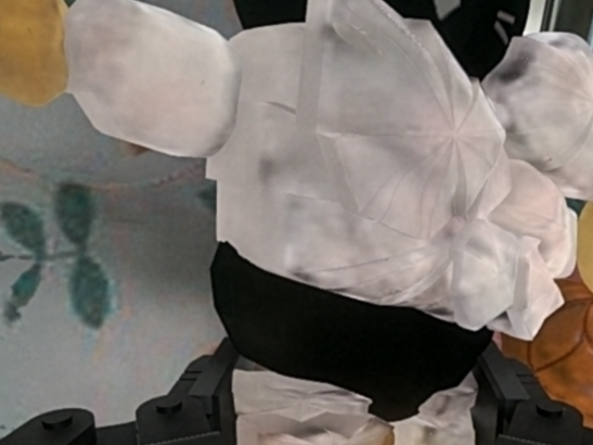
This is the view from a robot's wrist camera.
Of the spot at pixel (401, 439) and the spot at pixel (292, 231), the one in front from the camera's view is the spot at pixel (292, 231).
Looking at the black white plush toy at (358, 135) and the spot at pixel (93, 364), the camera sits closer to the black white plush toy at (358, 135).
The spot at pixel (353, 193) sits 4 inches from the camera.
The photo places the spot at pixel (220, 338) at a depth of 8 inches.
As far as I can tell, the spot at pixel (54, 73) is 5 inches from the camera.
